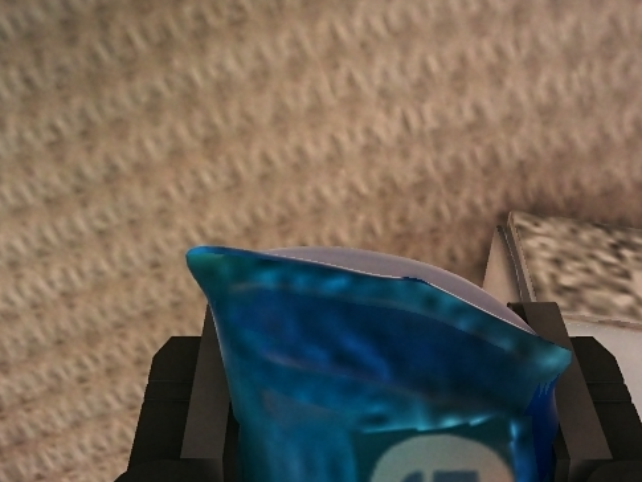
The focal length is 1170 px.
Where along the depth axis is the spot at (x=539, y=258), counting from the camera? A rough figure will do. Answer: 23 centimeters
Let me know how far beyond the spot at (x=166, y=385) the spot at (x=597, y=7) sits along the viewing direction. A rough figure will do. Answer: 7 centimeters
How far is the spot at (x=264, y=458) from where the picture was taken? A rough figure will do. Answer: 14 centimeters
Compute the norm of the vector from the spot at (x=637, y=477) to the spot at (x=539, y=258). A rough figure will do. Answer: 10 centimeters
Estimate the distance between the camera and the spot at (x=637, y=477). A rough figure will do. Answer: 13 centimeters
